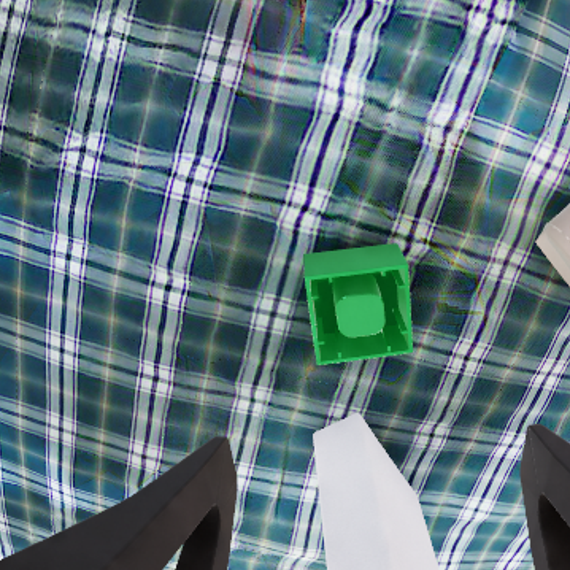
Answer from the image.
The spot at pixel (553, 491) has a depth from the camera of eight centimetres.
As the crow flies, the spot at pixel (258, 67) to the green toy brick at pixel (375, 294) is eight centimetres.
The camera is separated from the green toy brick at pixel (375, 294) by seventeen centimetres.
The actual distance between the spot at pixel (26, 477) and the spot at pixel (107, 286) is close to twelve centimetres.
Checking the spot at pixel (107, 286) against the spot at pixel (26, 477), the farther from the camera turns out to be the spot at pixel (26, 477).
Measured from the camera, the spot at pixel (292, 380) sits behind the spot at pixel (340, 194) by three centimetres.
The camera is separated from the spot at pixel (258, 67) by seventeen centimetres.
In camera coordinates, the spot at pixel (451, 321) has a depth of twenty centimetres.
